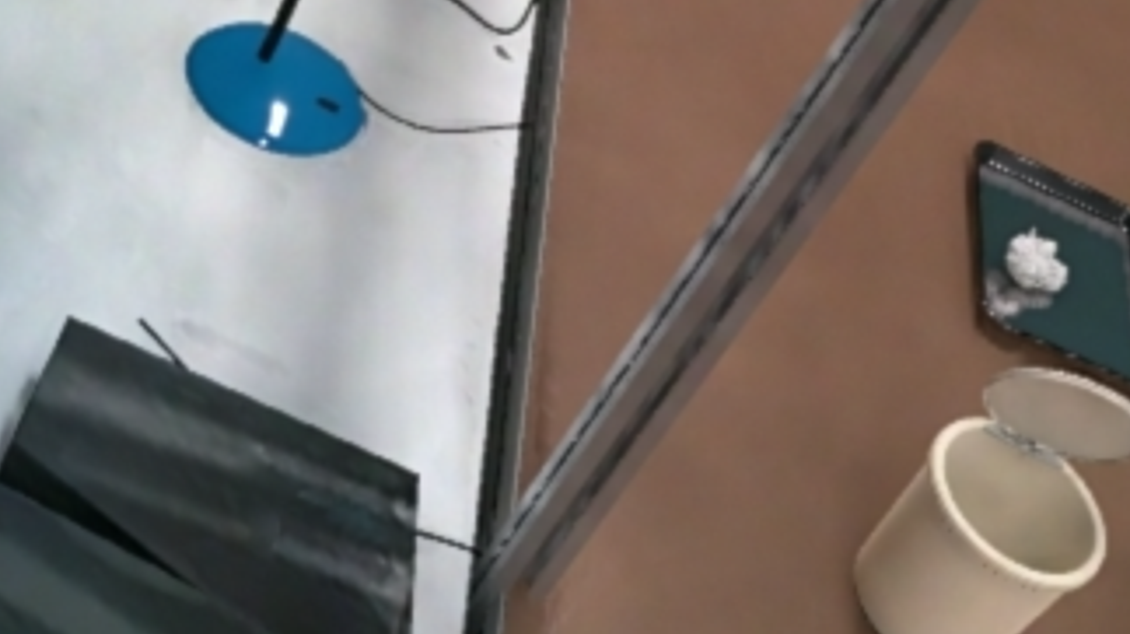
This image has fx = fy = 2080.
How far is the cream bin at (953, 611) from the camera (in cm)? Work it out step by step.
Real size: about 13.5 cm
Edges: (924, 467), (1087, 578)
Size in the image = sqrt((1087 - 924)^2 + (578 - 467)^2) = 197 px
Distance = focal length * real size / size in the image = 2080 * 13.5 / 197 = 142.5 cm
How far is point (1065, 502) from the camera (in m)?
1.51
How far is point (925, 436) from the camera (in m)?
1.68
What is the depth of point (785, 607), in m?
1.47
